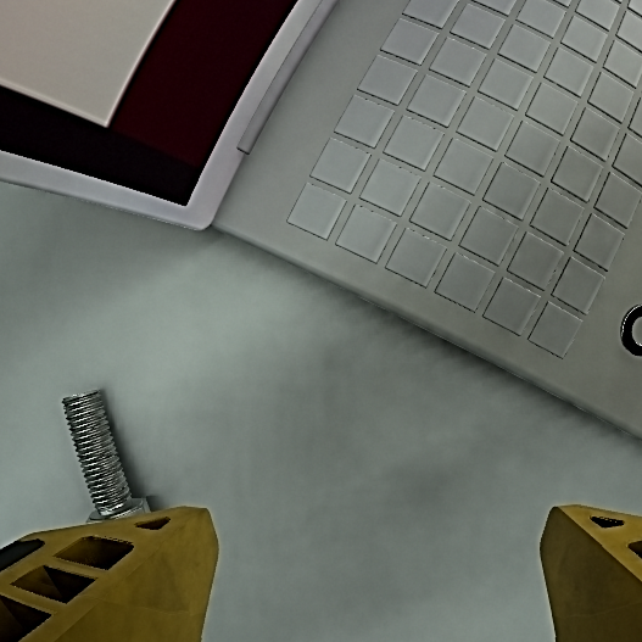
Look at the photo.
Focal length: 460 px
Query: how far away is the point at (12, 507) from the large steel bolt at (96, 439)
Use centimetres.
Result: 11.7 centimetres.
Query: For the point at (456, 377) and the point at (44, 617), which is farther from the camera?
Result: The point at (456, 377).
Query: I want to know how far the point at (490, 230) is from the point at (456, 377). Use centimetres.
Result: 5.8 centimetres.
Query: Determine the distance from the point at (256, 465) to the point at (56, 299). Use centimetres.
Result: 12.4 centimetres.
Query: Which is nearer to the camera, would you say: the point at (490, 230) or the point at (256, 465)?
Result: The point at (490, 230).
Query: Please estimate how far the point at (341, 256) lies from the point at (44, 617). Use centimetres.
Result: 13.3 centimetres.
